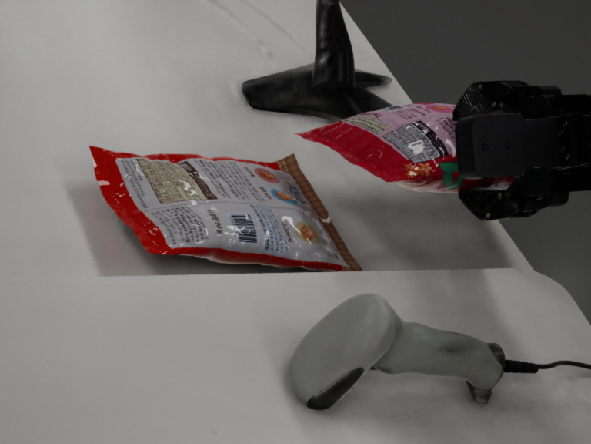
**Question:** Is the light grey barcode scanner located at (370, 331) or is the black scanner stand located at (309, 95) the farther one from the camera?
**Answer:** black scanner stand

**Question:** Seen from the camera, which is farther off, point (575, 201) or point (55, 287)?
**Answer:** point (575, 201)

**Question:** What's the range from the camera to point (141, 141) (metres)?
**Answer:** 1.61

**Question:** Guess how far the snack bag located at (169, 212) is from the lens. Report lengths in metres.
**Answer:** 1.45

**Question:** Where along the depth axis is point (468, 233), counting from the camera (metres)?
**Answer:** 1.62

